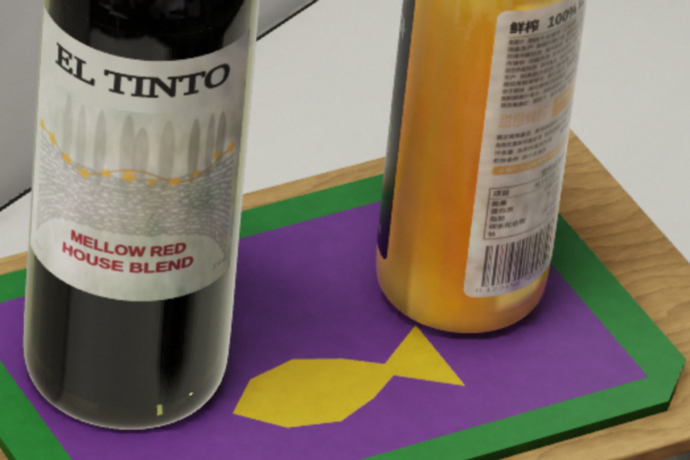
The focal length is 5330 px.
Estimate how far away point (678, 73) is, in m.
1.89
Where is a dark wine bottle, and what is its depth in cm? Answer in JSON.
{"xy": [155, 346], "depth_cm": 153.7}
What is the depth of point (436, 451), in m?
1.56
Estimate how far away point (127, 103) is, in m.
1.48
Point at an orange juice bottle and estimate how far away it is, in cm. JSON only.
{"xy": [452, 213], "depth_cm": 157.0}
